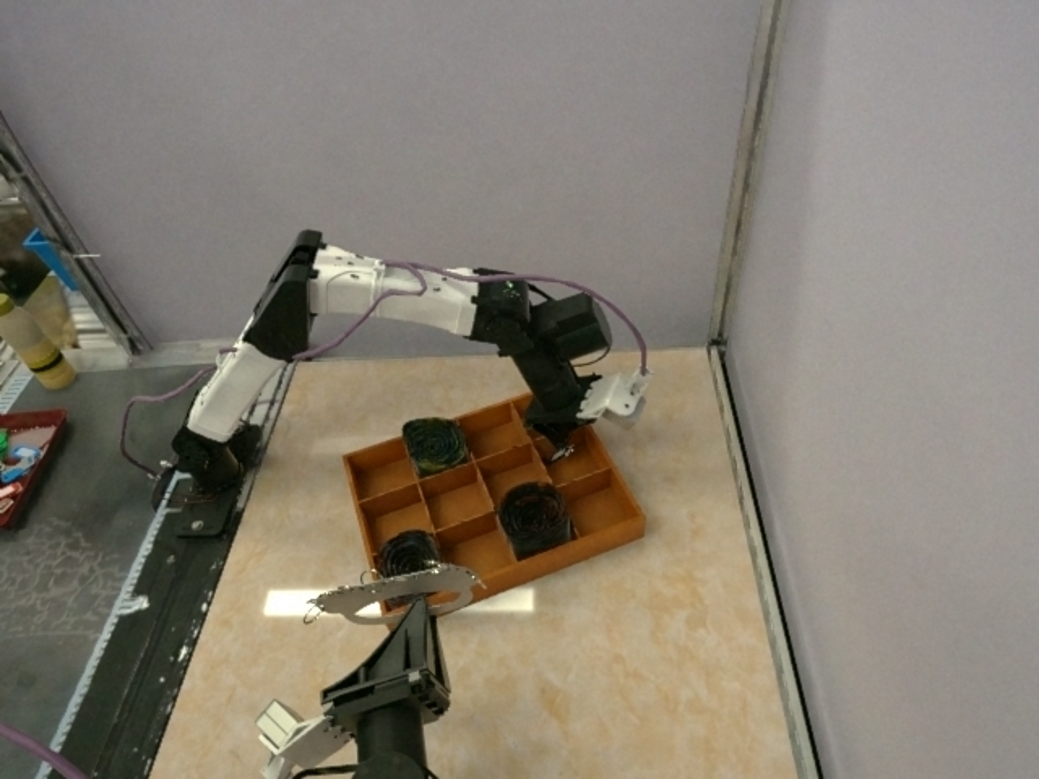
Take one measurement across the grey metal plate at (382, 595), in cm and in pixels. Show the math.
Real size: about 15.2 cm
Edges: (313, 607), (478, 580)
Size in the image = sqrt((478 - 313)^2 + (607 - 580)^2) = 167 px
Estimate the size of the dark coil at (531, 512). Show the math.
Real size: about 9.1 cm
Edges: (520, 483), (546, 551)
Size in the image = sqrt((546 - 520)^2 + (551 - 483)^2) = 73 px
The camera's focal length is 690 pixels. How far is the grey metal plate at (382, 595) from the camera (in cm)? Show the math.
Distance from the camera = focal length * real size / size in the image = 690 * 15.2 / 167 = 62.8 cm
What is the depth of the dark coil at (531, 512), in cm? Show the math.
Distance from the camera = focal length * real size / size in the image = 690 * 9.1 / 73 = 86.0 cm
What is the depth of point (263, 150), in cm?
98.5
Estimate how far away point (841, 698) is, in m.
0.709
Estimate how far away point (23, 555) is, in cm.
97.6
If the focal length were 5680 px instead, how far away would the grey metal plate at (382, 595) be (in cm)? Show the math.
Distance from the camera = focal length * real size / size in the image = 5680 * 15.2 / 167 = 517.0 cm
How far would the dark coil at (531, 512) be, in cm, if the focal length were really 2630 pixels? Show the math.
Distance from the camera = focal length * real size / size in the image = 2630 * 9.1 / 73 = 327.8 cm
